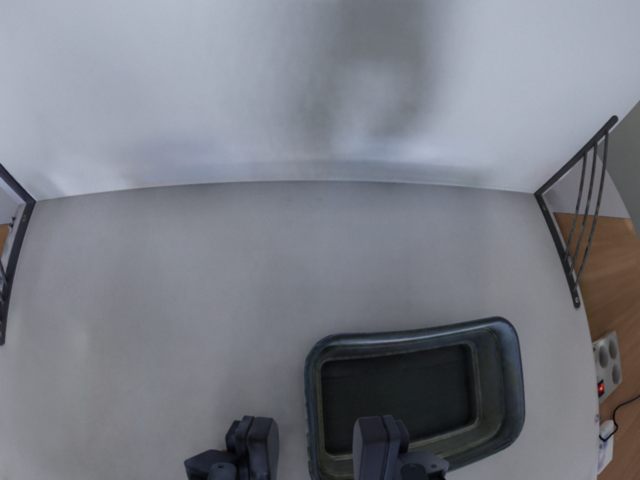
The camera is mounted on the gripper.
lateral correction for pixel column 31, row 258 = Left.
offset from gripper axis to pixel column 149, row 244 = 16cm left, then 11cm up.
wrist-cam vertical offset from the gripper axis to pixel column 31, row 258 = 9cm up.
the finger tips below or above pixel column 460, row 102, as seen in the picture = Below.
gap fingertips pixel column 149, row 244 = 22cm.
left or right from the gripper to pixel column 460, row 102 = Right.
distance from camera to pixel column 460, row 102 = 20cm.
